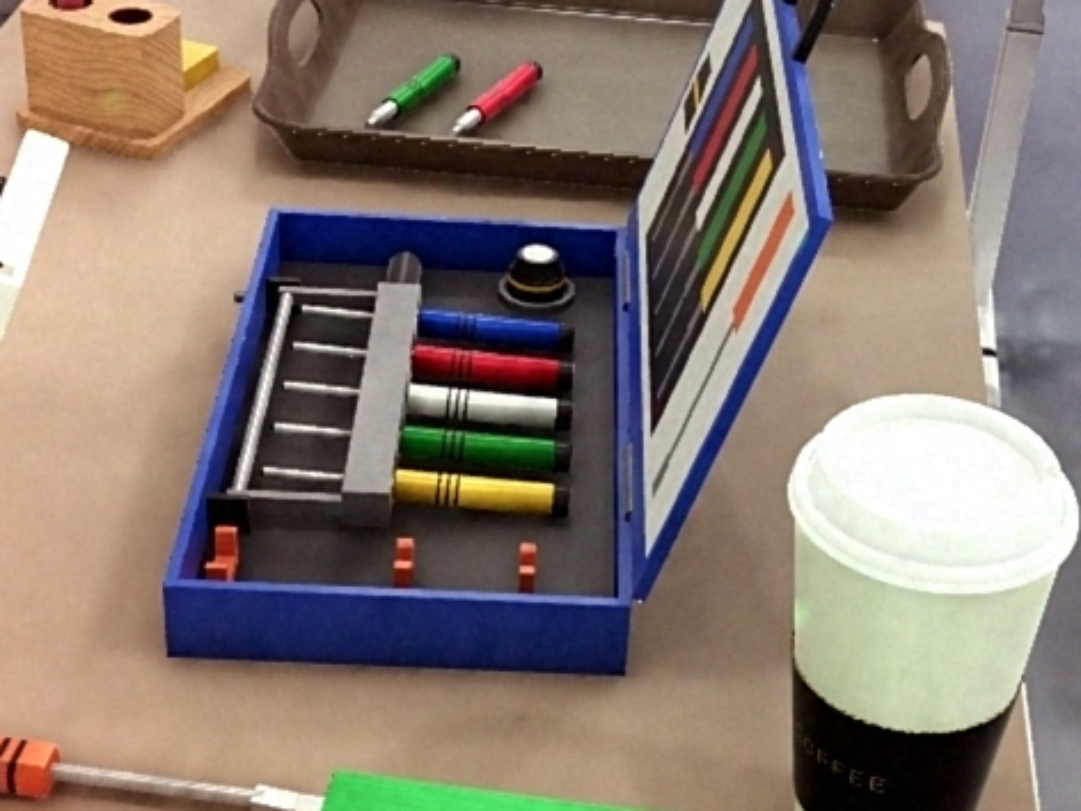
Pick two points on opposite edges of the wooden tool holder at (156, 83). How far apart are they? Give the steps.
Real size ≈ 12.3 cm
Opposite edges: (22, 50), (233, 103)
Size in the image = √((233 - 22)² + (103 - 50)²) = 218 px
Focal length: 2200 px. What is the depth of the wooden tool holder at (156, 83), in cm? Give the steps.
Distance from the camera = focal length · real size / size in the image = 2200 · 12.3 / 218 = 124.1 cm
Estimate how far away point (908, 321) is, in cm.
113.2
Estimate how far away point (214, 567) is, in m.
0.872
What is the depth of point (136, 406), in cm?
101.2
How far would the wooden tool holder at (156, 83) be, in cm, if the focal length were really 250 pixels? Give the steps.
Distance from the camera = focal length · real size / size in the image = 250 · 12.3 / 218 = 14.1 cm
